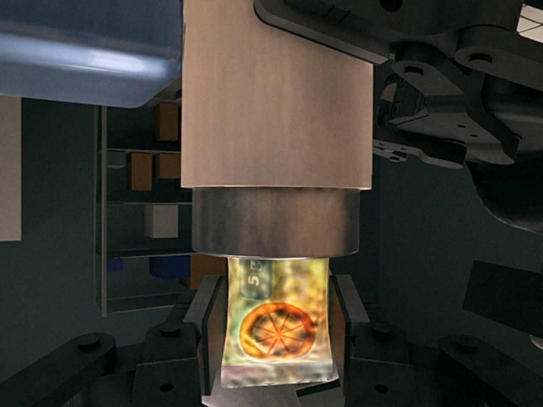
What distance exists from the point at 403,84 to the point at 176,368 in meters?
0.134

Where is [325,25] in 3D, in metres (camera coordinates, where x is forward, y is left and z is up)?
(0.113, -0.014, 0.045)

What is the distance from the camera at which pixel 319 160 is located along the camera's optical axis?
120 millimetres

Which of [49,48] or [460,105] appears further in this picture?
[49,48]

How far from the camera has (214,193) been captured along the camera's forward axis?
128 mm

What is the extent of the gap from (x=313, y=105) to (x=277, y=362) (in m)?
0.090

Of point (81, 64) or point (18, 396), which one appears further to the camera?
point (81, 64)

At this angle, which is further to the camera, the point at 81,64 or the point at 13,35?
the point at 81,64

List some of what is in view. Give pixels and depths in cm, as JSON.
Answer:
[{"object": "yellow wrapped candy", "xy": [291, 331], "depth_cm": 14.7}]

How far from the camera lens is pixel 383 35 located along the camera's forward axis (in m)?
0.114

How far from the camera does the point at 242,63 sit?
4.69 inches

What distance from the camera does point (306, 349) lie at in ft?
0.497

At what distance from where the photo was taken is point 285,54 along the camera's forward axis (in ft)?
0.386

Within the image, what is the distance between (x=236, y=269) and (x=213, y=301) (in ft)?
0.061

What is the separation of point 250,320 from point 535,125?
0.354 feet

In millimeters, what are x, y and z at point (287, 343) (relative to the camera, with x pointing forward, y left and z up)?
(149, -5, -47)

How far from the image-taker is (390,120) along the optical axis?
6.85 inches

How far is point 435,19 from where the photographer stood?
108 mm
